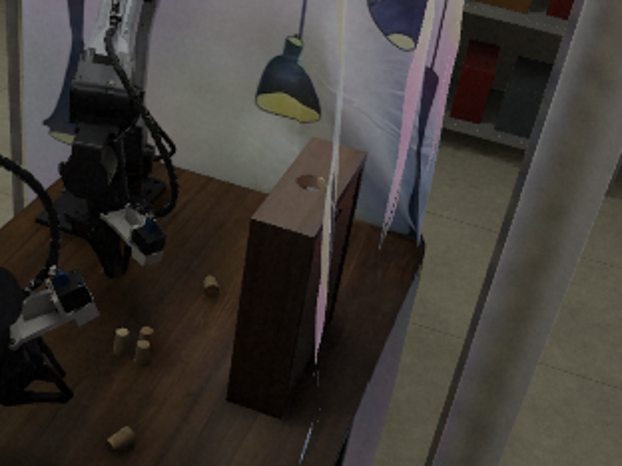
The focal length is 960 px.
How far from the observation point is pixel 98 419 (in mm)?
1125

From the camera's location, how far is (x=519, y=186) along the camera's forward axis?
62.47 inches

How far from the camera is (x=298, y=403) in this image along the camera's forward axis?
1.202m

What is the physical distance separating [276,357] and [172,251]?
374 millimetres

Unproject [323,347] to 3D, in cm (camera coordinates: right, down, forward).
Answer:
(1.8, 15.7, 130.3)

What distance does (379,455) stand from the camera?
7.138 ft

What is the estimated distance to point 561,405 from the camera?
2.422 m

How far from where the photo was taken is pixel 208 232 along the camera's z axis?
1.497m

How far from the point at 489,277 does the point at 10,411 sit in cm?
88.9

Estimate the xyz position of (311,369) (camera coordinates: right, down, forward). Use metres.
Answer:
(0.001, 0.181, 1.261)

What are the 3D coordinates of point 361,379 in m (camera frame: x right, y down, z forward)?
(0.067, 0.194, 1.259)

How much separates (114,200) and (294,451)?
397mm

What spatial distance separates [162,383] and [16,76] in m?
0.852

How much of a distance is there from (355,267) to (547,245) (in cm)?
120.0

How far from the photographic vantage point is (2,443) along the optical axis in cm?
107.0

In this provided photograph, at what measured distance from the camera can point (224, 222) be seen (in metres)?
1.528

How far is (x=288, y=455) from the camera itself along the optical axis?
3.688 feet
